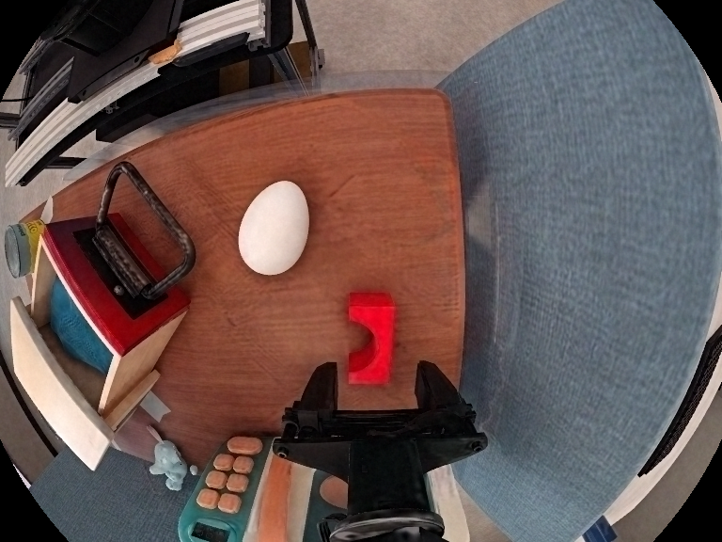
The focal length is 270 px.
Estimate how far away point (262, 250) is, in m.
0.143
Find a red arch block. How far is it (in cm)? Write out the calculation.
Pixel: (362, 368)
Opposite edges: (372, 292), (372, 383)
Apparent span = 383 − 292 = 91 px
Actual span ≈ 6.4 cm
Depth = focal length × actual span ÷ apparent span = 270 × 6.4 ÷ 91 = 19.0 cm
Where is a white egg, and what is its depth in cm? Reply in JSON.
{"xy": [267, 216], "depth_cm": 14.1}
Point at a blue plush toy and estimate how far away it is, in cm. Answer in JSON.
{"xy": [164, 454], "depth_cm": 21.4}
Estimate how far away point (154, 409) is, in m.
0.224
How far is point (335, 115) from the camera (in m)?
0.164
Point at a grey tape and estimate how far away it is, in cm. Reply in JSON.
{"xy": [149, 399], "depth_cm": 22.1}
